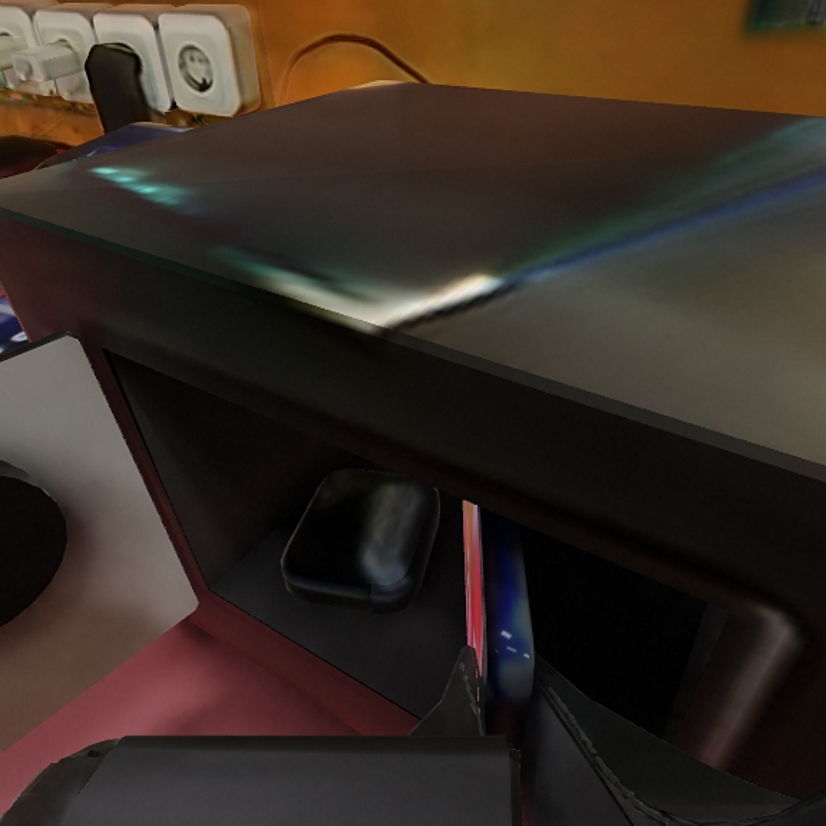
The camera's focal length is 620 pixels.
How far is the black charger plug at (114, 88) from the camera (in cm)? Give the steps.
True span ~ 5.8 cm
Opposite edges: (92, 95), (150, 78)
Span in the image = sqrt((150 - 92)**2 + (95 - 78)**2) = 60 px
Distance from the camera = focal length * true span / span in the image = 620 * 5.8 / 60 = 59.9 cm
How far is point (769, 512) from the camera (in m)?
0.072
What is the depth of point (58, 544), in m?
0.144
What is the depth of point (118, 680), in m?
0.215
